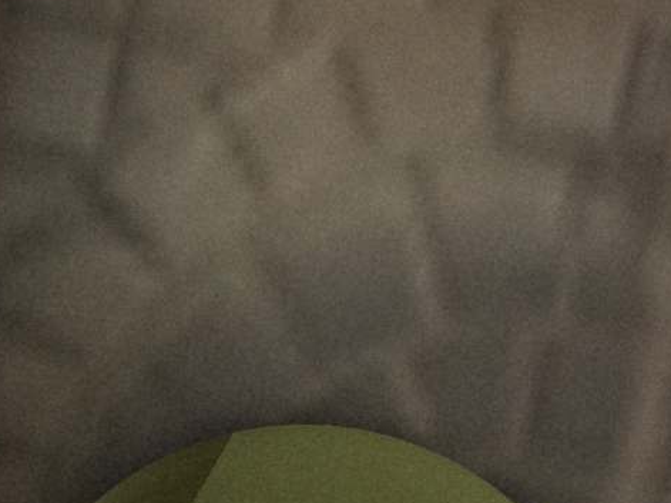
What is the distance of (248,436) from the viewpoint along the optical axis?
0.388 feet

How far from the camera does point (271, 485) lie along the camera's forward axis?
0.09m

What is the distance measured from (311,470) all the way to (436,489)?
0.03 meters

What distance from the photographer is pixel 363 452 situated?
109 mm

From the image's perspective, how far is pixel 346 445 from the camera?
112mm

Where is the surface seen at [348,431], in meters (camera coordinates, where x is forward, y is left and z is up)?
(0.121, -0.003, -0.048)

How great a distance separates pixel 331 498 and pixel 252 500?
1.5cm

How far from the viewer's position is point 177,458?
0.386 feet

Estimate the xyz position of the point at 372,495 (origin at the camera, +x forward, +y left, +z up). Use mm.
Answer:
(91, -8, -49)

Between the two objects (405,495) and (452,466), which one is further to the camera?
(452,466)

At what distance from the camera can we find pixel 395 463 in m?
0.11

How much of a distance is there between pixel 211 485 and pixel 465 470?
0.07 meters

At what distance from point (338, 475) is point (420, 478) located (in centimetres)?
2.1

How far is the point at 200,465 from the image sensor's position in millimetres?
107

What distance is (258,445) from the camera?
11.2 centimetres

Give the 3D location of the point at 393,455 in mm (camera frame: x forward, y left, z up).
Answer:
(111, -14, -51)

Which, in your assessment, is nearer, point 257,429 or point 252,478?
point 252,478

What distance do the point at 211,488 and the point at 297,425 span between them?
1.25 inches

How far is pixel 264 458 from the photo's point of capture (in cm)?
10.5

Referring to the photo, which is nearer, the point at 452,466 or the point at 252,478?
the point at 252,478
